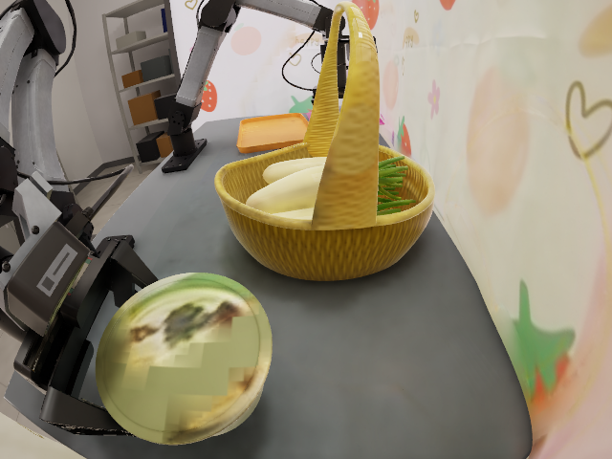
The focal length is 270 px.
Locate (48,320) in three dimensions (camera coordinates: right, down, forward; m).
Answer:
(-0.100, 0.035, 0.068)

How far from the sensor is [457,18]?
27.5cm

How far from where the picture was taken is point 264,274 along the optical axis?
1.059 feet

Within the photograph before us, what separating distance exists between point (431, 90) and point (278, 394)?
1.772 feet

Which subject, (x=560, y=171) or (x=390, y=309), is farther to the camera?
(x=390, y=309)

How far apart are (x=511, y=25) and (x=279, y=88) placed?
92.0cm

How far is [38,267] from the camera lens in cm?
7.0

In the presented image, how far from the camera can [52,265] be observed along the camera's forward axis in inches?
2.97

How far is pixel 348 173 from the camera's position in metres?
0.198

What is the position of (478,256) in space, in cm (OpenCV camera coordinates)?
(21.0, 3.3, 28.5)

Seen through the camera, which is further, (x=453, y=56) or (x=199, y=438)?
(x=453, y=56)

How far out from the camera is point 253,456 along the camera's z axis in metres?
0.160

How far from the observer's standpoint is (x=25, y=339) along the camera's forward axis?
0.084m

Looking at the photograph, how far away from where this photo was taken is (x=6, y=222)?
0.120 meters

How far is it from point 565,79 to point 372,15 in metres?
0.892

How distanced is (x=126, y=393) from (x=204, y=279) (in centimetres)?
9.0

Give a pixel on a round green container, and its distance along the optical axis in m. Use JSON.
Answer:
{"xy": [168, 382], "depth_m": 0.114}

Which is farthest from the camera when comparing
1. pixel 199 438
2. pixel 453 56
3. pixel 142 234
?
pixel 142 234
